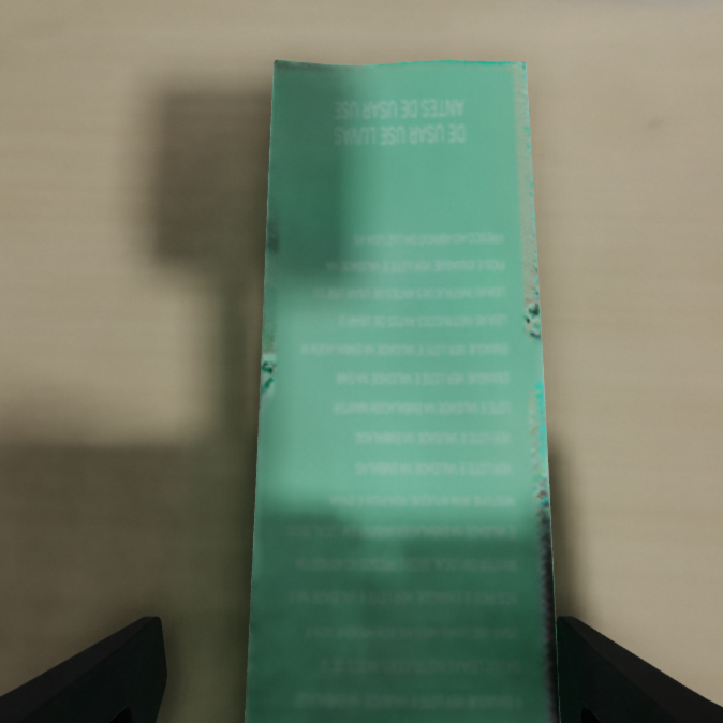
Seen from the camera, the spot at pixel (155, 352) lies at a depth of 13 centimetres.
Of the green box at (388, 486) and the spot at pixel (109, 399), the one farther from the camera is the spot at pixel (109, 399).
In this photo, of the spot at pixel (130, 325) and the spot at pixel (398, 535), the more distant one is the spot at pixel (130, 325).
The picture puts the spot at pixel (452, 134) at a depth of 11 centimetres.
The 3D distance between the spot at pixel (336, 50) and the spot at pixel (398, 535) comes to 12 centimetres.
